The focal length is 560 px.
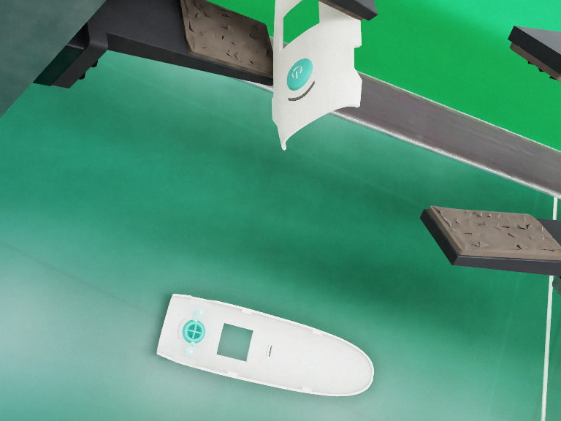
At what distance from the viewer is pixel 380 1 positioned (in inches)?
17.40

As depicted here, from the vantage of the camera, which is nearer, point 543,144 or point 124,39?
point 124,39

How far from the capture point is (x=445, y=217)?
0.197 metres

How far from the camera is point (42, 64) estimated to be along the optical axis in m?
0.159

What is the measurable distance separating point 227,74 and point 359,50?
0.792ft

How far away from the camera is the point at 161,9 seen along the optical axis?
188 millimetres

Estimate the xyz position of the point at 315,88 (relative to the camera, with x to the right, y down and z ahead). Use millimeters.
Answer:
(12, -41, 186)

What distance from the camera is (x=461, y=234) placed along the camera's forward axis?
0.189 metres

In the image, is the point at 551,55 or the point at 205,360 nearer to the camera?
the point at 551,55

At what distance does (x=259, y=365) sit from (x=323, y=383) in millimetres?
43

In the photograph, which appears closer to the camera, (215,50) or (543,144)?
(215,50)

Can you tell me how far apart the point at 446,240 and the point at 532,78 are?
1.162 feet

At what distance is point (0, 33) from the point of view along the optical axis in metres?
0.142

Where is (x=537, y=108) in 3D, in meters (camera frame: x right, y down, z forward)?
(0.217, -0.086, 0.475)

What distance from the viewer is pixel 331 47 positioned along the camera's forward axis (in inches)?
7.39

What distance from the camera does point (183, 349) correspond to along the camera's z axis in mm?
321

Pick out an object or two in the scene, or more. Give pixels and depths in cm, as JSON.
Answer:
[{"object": "white thermometer shell", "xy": [309, 73], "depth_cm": 18.8}]

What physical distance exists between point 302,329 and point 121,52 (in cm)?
21.9
